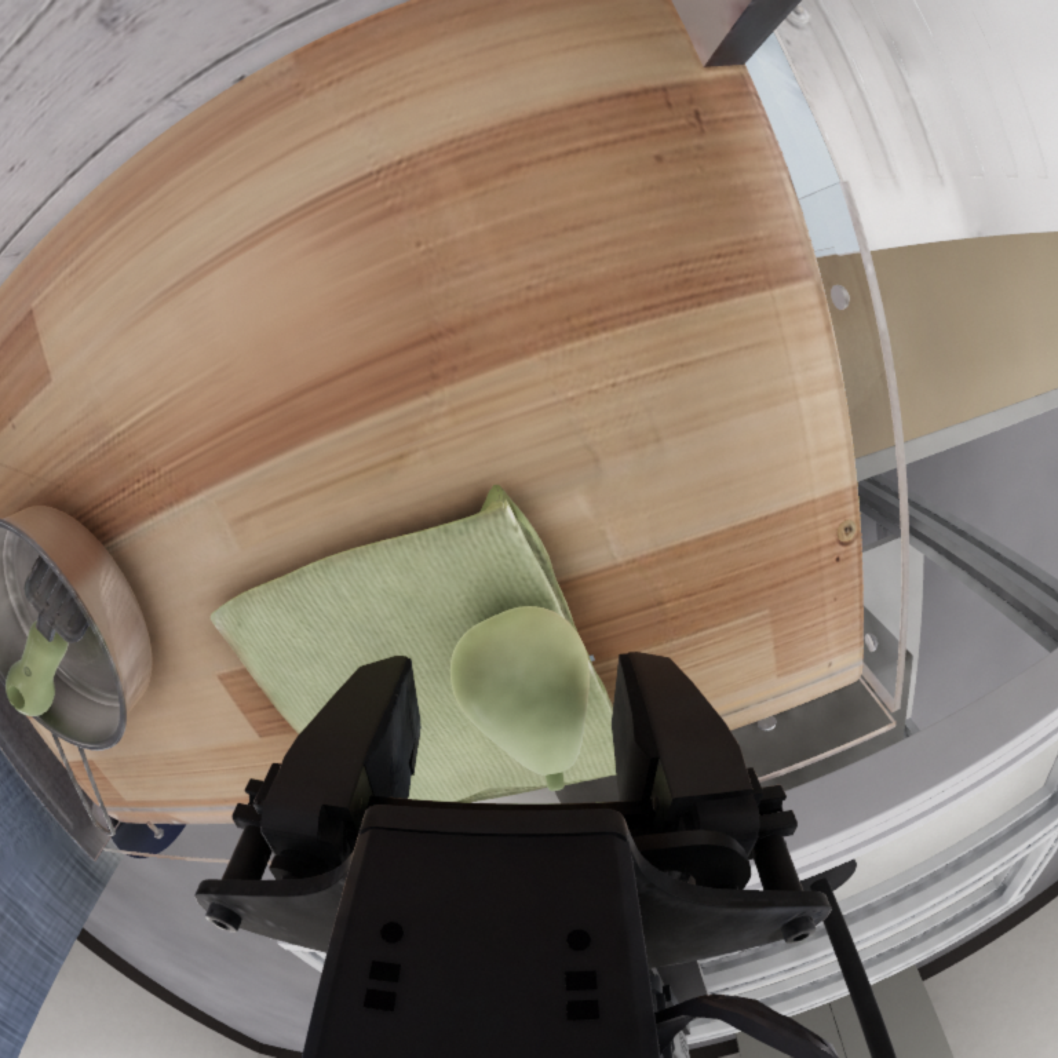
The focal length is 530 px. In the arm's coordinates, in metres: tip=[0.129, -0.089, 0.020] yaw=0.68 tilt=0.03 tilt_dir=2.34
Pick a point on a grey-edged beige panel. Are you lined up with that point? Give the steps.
Grey-edged beige panel: at (976, 429)
Spot straight below the gripper: (518, 632)
Offset right in the picture ≈ 0.238 m
Offset up in the picture ≈ 0.054 m
Picture right, in the arm's axes = (cos(yaw), sin(yaw)) = (cos(0.68), sin(0.68)) = (0.778, 0.629)
Picture up, in the arm's axes = (-sin(yaw), cos(yaw)) = (-0.629, 0.778)
Move = offset right · picture right + offset up · picture up = 0.238 · (0.778, 0.629) + 0.054 · (-0.629, 0.778) = (0.151, 0.192) m
Target = tip + move = (0.129, -0.089) + (0.151, 0.192) = (0.280, 0.103) m
Distance to move = √(0.151² + 0.192²) = 0.244 m
Lined up (within 0.02 m)? 0.244 ≥ 0.02, so no
